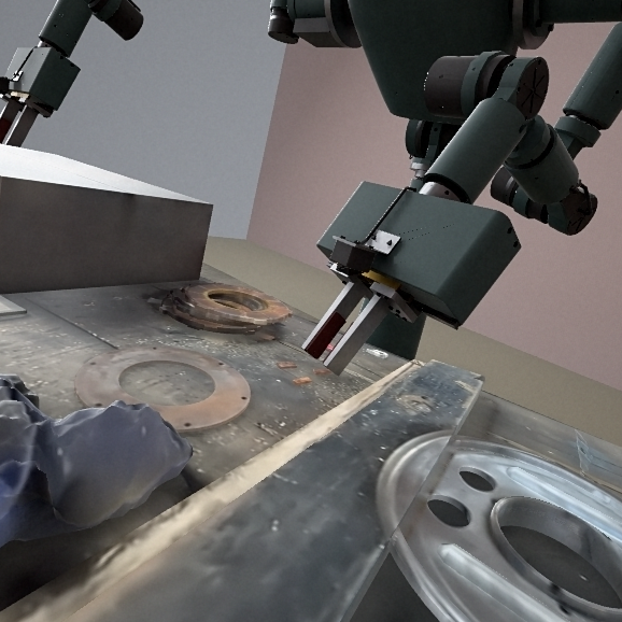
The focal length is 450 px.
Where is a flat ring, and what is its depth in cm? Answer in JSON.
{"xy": [201, 414], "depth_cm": 25.7}
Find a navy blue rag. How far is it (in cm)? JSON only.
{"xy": [85, 457], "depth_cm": 18.4}
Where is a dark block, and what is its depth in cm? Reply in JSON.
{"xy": [17, 248], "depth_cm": 35.7}
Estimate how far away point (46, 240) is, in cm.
37.4
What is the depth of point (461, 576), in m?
0.17
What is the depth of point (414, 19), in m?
0.78
